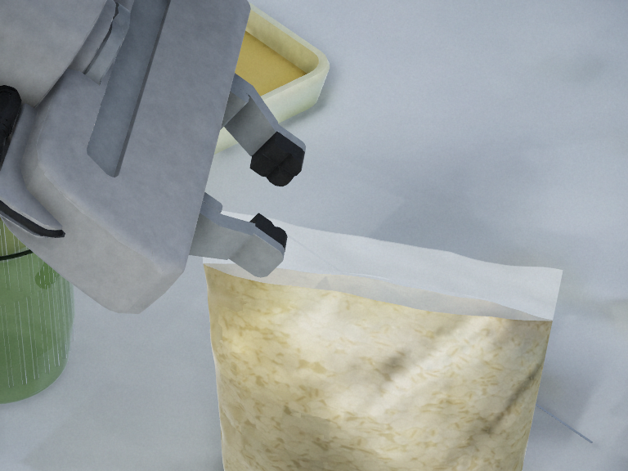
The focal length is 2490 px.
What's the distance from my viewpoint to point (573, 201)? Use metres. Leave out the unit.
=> 1.31
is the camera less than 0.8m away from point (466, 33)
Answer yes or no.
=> No.
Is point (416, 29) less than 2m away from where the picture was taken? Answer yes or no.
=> Yes.
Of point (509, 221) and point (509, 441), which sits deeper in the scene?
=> point (509, 221)
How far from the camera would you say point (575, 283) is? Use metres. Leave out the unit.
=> 1.26
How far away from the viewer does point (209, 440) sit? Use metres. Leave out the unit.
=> 1.17
